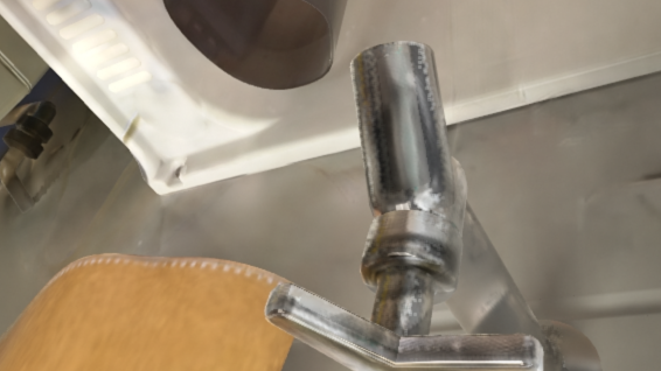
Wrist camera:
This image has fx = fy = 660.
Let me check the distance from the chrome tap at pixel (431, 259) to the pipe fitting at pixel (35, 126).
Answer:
48.1 cm.
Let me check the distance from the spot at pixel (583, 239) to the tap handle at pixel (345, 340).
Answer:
15.3 cm.
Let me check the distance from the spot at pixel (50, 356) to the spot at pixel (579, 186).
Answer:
20.9 cm.
